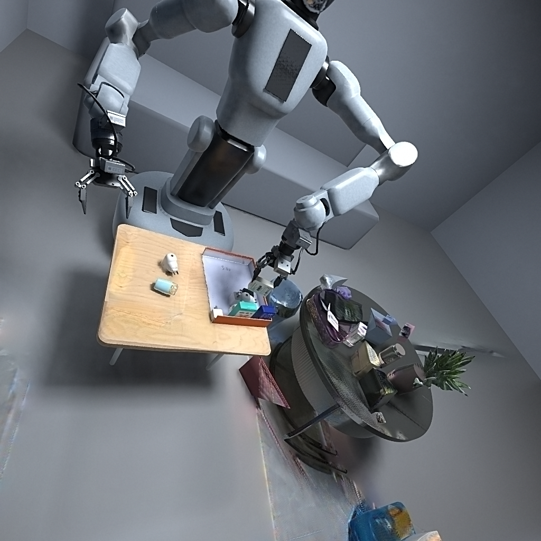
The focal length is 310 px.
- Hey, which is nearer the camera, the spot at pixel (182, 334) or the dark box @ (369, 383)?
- The spot at pixel (182, 334)
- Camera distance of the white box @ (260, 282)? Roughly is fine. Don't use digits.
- One hundred three centimetres
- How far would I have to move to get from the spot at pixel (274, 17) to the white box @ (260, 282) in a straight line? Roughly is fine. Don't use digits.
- Seventy-five centimetres
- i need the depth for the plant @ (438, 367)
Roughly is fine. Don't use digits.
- One hundred fifteen centimetres
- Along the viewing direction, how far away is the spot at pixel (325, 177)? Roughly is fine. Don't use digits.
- Two hundred forty-eight centimetres
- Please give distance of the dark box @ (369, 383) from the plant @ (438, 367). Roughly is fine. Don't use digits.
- Twenty-seven centimetres
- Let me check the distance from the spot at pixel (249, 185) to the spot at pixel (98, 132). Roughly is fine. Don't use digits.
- One hundred thirty-four centimetres
